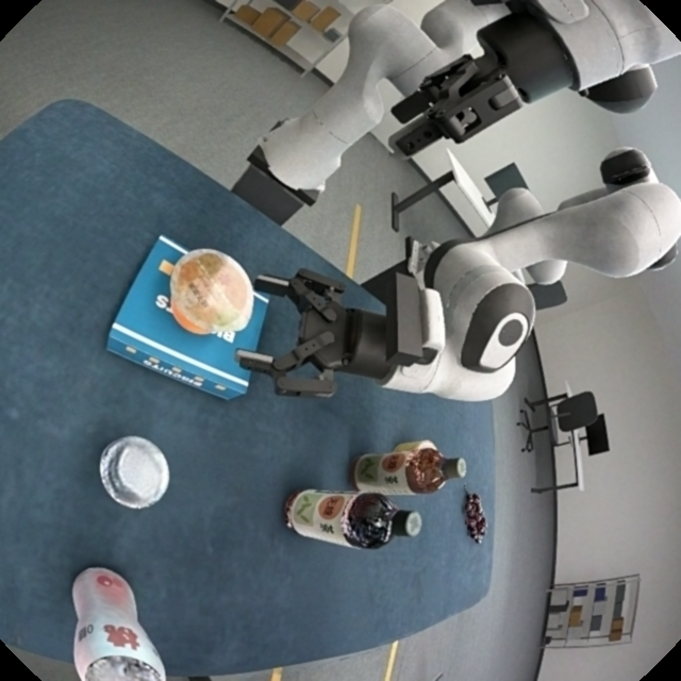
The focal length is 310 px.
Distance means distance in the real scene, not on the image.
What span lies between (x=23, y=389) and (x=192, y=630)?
0.319m

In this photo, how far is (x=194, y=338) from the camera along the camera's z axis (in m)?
0.309

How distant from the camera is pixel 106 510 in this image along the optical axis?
221mm

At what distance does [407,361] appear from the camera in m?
0.281

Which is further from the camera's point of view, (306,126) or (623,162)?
(306,126)

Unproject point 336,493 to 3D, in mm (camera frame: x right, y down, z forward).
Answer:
(-4, 180, 338)

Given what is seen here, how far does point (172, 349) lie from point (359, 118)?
0.469m

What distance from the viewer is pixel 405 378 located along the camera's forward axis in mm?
328

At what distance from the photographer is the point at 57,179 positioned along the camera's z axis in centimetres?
25.5

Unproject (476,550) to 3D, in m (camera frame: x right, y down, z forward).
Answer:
(0.375, 0.581, 0.670)

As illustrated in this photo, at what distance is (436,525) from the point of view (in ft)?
1.906

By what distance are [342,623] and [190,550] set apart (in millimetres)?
279

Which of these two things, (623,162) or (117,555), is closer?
(117,555)

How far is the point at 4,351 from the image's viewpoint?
185mm

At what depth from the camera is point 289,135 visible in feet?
1.639

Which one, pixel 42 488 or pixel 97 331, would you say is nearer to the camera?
pixel 42 488

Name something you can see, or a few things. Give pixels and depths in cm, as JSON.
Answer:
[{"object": "reddish brown bottle", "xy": [400, 476], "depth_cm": 39.0}, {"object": "orange cup", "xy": [214, 299], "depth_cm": 28.0}, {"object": "pink drink bottle", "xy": [101, 594], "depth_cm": 14.2}, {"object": "dark brown bottle", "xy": [361, 521], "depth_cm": 27.7}]

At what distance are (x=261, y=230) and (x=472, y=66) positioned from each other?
415 millimetres
